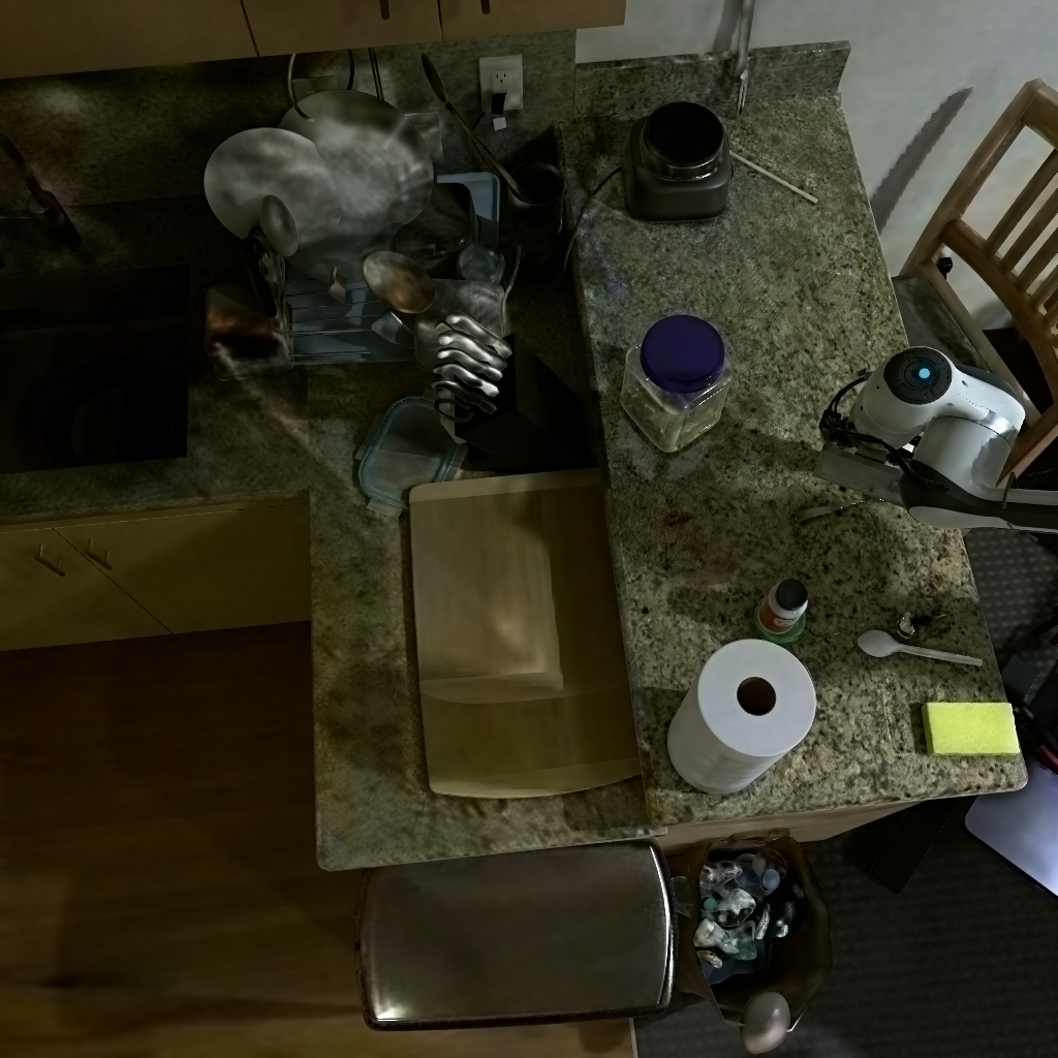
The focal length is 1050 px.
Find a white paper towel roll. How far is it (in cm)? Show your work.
Pixel: (711, 723)
Opposite edges: (690, 689), (792, 748)
Apparent size = sqrt((792 - 690)^2 + (748 - 689)^2) = 118 px
Real size: about 12.7 cm
Distance = focal length * real size / apparent size = 1050 * 12.7 / 118 = 113.0 cm
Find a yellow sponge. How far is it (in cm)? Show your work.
Pixel: (993, 718)
Opposite edges: (923, 728), (1015, 728)
Apparent size = 1015 - 923 = 92 px
Real size: about 11.7 cm
Distance = focal length * real size / apparent size = 1050 * 11.7 / 92 = 133.5 cm
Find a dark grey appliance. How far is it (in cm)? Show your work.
Pixel: (678, 186)
Opposite edges: (674, 102), (681, 221)
Apparent size = sqrt((681 - 674)^2 + (221 - 102)^2) = 119 px
Real size: about 18.4 cm
Distance = focal length * real size / apparent size = 1050 * 18.4 / 119 = 162.4 cm
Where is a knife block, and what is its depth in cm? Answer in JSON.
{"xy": [521, 431], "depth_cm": 154.1}
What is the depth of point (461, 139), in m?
1.827
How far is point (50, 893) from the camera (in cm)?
225.8
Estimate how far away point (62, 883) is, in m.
2.265
